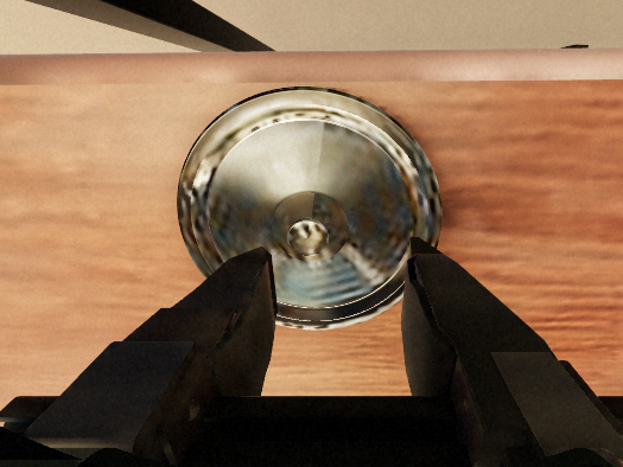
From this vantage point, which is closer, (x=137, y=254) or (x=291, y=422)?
(x=291, y=422)

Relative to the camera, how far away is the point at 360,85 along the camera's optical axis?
0.09 m

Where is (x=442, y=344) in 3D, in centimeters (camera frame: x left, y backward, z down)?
(-2.1, -4.4, 1.7)

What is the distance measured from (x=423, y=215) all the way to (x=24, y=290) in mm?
174

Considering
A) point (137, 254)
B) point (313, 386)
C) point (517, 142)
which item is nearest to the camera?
point (517, 142)

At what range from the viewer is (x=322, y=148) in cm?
9.8

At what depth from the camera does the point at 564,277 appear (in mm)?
110

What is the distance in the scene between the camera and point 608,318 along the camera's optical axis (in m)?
0.12

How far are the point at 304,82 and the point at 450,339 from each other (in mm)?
85

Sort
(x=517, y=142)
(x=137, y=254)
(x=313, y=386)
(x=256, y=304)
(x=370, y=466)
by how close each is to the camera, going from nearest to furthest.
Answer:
(x=370, y=466) → (x=256, y=304) → (x=517, y=142) → (x=137, y=254) → (x=313, y=386)

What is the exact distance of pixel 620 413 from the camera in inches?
1.51

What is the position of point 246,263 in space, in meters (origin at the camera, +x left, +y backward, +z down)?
(0.015, -0.073, 0.007)

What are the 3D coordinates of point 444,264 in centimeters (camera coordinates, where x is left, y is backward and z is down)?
(-3.1, -6.3, 0.7)

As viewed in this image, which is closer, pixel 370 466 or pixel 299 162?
pixel 370 466

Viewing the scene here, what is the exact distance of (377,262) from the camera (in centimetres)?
11.6

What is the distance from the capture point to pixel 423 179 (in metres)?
0.10

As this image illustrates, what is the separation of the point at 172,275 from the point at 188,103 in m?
0.07

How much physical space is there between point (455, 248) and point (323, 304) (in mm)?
61

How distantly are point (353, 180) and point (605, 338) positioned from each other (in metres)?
0.14

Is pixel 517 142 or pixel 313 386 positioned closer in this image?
pixel 517 142

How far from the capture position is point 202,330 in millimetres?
50

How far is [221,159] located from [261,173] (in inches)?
0.59

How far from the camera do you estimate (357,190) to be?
0.10 meters
